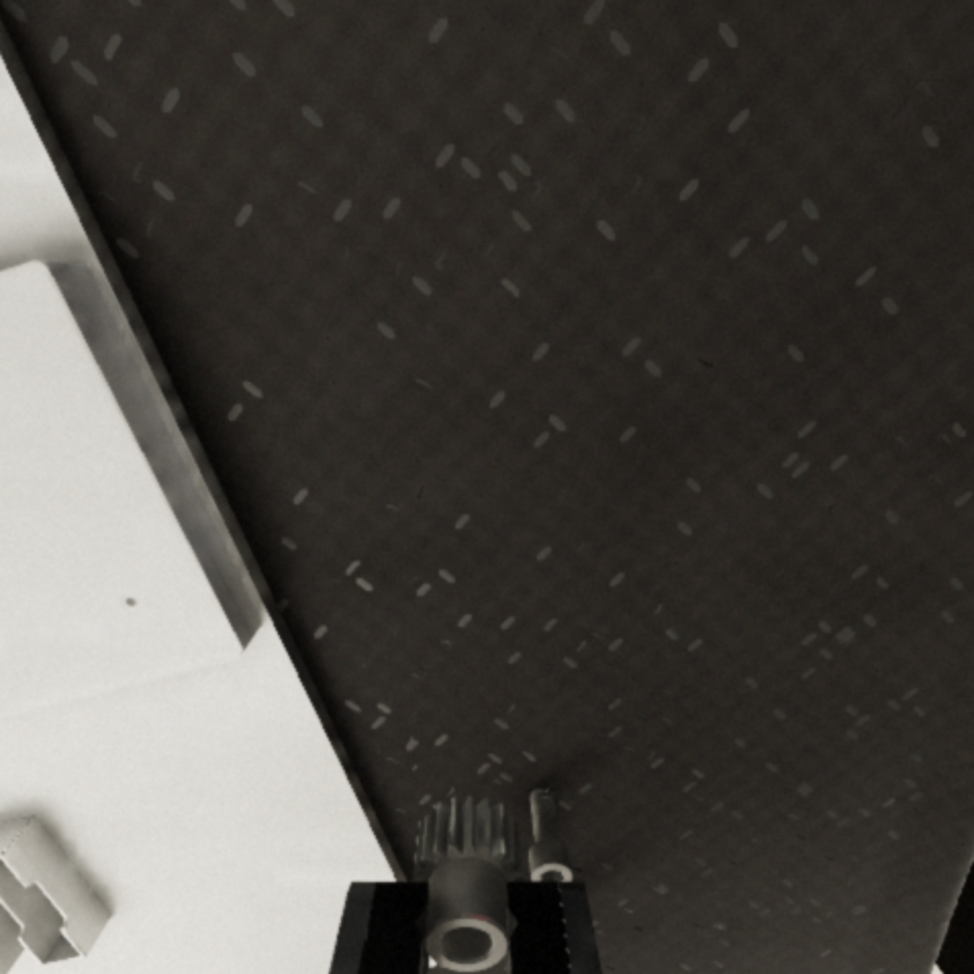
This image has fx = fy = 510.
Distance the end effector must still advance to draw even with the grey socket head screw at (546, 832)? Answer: approx. 52 millimeters
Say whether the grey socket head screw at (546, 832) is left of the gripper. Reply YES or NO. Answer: NO
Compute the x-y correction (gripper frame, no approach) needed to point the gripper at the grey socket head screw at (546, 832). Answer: right 24 millimeters, then down 54 millimeters
